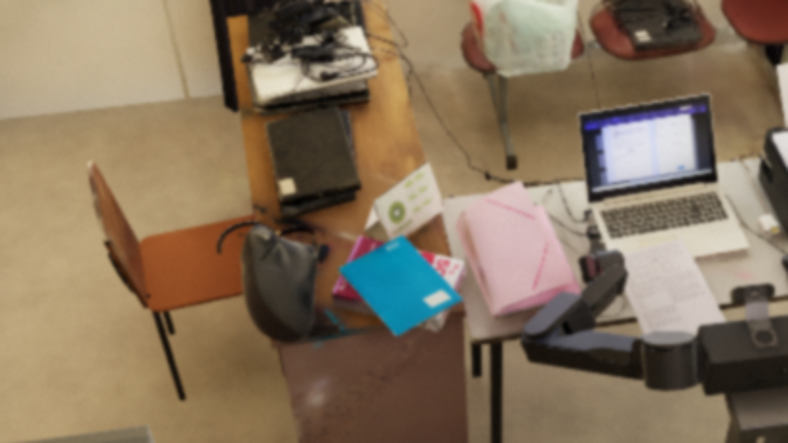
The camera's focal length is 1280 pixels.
1. Could you estimate how far the open laptop located at (663, 151) is from the camera, in feet? A rough figure will do. Answer in JSON.
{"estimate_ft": 12}
2. would the open laptop located at (663, 151) be more than 0.8 feet across
Answer in JSON.
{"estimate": true}
3. What's the camera depth reading for the pink elastic folder, in feet? A rough figure will do. Answer in JSON.
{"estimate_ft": 11}
